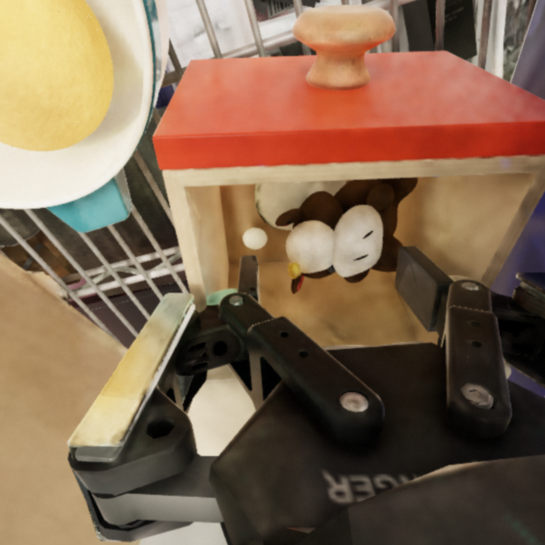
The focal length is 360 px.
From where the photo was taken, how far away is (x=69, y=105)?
12.2 centimetres

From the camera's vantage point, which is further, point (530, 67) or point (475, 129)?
point (530, 67)

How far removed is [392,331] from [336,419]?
13.4 cm

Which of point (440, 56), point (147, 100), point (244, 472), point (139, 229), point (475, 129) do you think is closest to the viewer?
point (244, 472)

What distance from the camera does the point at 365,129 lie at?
0.094m

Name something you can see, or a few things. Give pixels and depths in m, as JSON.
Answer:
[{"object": "brown toy", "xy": [351, 236], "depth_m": 0.149}]

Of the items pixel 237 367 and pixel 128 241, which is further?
pixel 128 241

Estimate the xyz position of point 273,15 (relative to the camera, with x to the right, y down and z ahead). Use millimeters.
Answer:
(1, -323, 451)

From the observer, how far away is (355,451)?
0.071 meters

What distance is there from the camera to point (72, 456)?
68 millimetres

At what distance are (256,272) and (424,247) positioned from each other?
8.8cm

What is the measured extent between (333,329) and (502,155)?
11.8 centimetres

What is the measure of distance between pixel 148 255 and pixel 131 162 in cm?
34.7

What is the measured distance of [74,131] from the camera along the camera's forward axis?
13.3 cm

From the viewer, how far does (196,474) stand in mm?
75

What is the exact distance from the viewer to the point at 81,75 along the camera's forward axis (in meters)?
0.120

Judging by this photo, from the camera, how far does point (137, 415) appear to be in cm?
7.7

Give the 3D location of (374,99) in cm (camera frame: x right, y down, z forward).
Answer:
(3.1, -5.4, 11.1)
